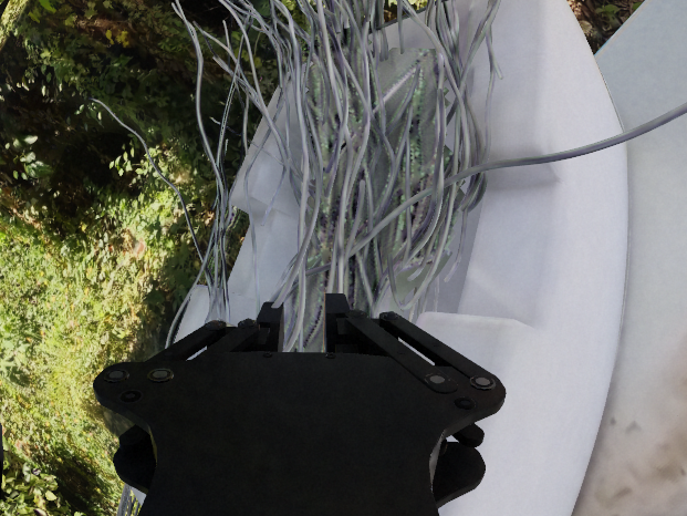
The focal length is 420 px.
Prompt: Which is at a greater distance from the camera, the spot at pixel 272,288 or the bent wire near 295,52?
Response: The spot at pixel 272,288.

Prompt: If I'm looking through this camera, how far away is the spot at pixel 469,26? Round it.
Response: 24 centimetres.

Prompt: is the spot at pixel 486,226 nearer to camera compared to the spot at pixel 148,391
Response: Nope.

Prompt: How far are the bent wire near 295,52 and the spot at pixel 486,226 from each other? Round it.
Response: 16 centimetres.

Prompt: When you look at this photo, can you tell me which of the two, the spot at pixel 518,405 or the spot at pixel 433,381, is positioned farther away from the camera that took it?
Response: The spot at pixel 518,405.

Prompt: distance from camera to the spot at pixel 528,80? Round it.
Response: 19 centimetres.

